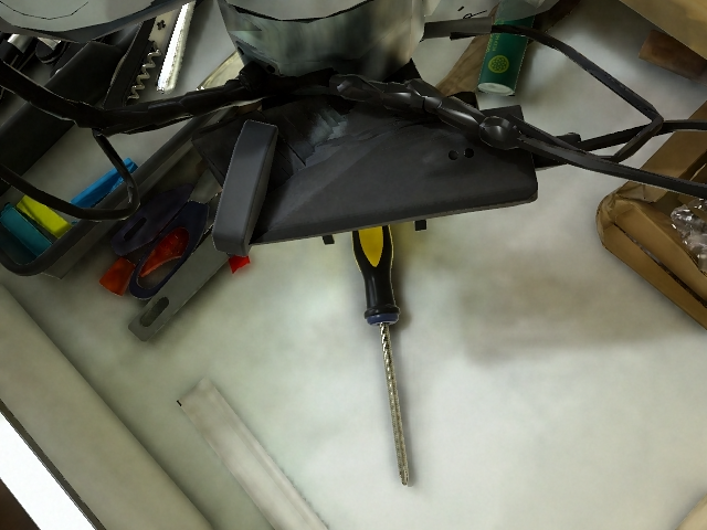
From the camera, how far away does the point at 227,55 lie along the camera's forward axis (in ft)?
1.924

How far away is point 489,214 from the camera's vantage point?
53.4 centimetres

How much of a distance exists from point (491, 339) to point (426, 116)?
23.3 cm

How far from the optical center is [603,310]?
1.656ft

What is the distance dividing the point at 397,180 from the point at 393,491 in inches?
9.95

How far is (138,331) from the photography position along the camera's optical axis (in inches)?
20.85

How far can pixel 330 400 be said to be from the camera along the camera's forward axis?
1.682ft

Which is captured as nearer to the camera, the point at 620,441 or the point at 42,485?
the point at 42,485

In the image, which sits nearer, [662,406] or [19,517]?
[662,406]

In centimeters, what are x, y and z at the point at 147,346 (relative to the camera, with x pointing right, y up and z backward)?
(-14.4, -5.7, -54.1)

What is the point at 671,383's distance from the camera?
486 mm

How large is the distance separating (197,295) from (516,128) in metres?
0.326

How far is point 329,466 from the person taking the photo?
19.70 inches

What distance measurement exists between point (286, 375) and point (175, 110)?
23.1 cm

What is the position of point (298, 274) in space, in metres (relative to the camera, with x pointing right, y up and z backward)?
(-0.038, -0.007, -0.541)

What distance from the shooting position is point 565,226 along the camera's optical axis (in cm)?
52.4

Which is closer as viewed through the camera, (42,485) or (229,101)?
(229,101)

